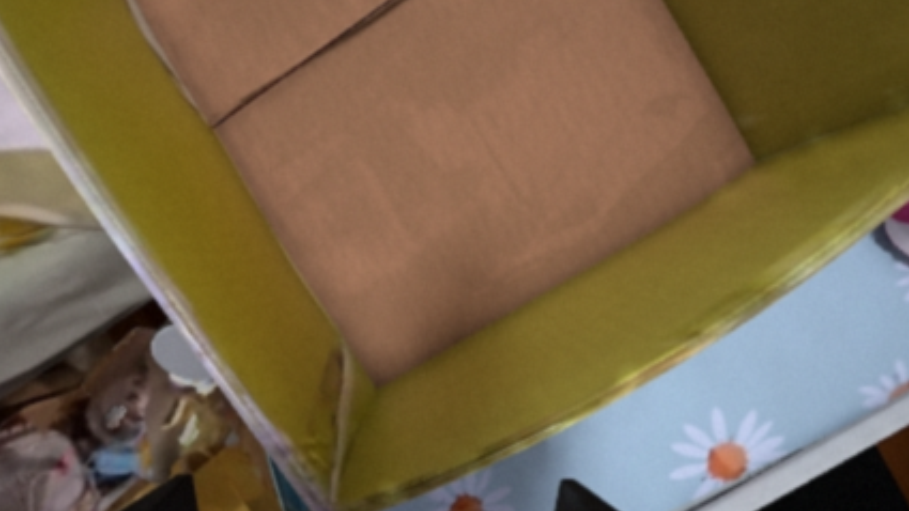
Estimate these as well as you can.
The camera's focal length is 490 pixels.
pixel (381, 231) separation from fingertips (m) = 0.175
the brown cardboard at pixel (443, 48) left-right offset from the gripper axis (m; positive means right) = 0.031
the yellow-green cardboard box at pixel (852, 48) left-right relation to gripper = right
TCP vertical move in camera frame for the yellow-green cardboard box = up
pixel (668, 411) sideways distance from gripper (m; use signs: + is right) = 0.156
fingers to the brown cardboard at pixel (443, 48) forward along the tool axis (m) = 0.200
